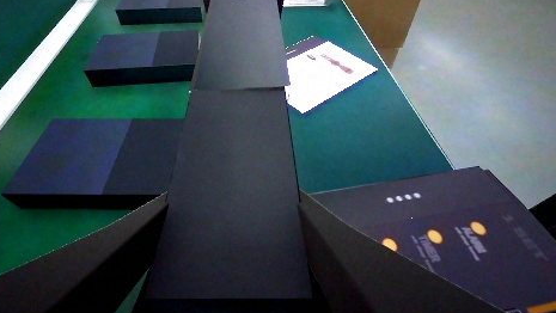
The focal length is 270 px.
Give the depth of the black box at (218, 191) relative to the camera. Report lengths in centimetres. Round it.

7

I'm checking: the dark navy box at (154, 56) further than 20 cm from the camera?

yes

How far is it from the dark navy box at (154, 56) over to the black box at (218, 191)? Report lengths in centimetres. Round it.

42

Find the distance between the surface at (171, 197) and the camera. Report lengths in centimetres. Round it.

6

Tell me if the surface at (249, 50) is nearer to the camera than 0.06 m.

no

